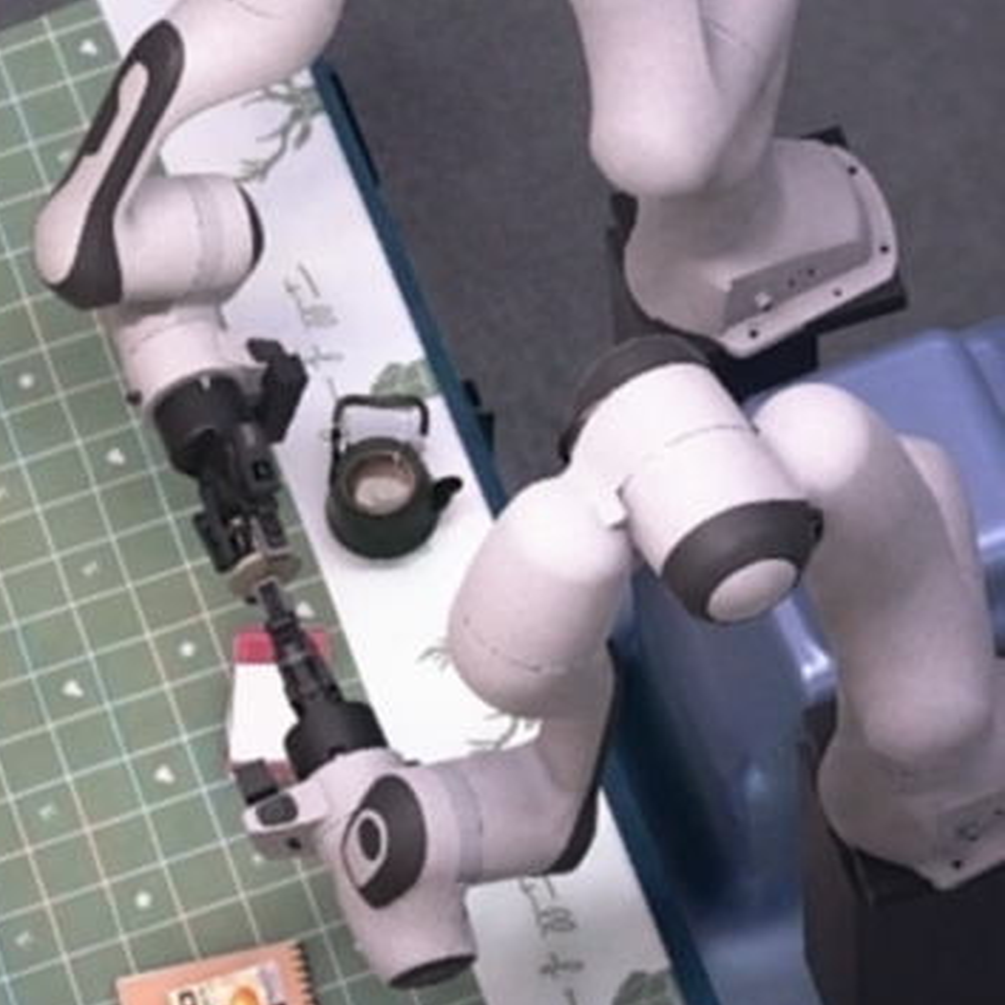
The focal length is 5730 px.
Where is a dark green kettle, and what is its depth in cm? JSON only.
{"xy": [364, 523], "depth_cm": 464.3}
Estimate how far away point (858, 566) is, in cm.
406.0
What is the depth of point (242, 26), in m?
4.31
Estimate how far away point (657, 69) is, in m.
4.38
